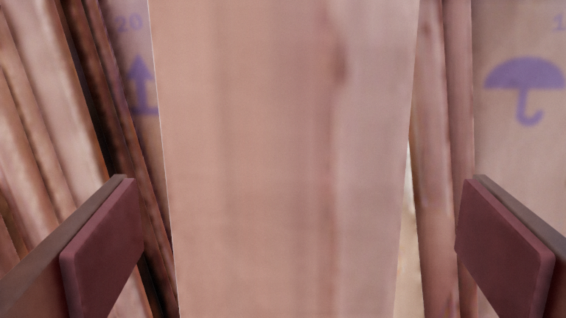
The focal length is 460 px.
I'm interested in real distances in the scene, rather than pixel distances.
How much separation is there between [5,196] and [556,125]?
31.3 cm

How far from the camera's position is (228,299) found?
0.15 meters

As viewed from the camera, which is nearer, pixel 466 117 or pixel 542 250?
pixel 542 250

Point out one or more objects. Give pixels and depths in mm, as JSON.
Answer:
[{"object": "long dark brown plank", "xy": [147, 195], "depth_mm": 308}]

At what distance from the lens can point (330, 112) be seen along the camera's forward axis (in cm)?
12.4

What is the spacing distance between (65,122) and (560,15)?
277 mm

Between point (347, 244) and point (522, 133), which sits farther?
point (522, 133)

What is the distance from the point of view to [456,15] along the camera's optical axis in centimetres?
23.4

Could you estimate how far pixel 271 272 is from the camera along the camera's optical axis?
146 millimetres

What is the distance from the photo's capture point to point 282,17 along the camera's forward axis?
11.9 centimetres

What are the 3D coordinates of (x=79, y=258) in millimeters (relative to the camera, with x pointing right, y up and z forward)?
(-41, -20, 94)

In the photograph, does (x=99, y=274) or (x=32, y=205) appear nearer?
(x=99, y=274)

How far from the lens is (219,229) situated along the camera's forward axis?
145 mm

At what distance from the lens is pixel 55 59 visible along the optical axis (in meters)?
0.22

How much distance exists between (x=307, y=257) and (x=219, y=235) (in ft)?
0.10

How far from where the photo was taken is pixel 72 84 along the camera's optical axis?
230 millimetres

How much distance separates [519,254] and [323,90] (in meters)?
0.06

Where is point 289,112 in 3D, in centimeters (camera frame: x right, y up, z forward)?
(0.2, 1.3, 12.7)
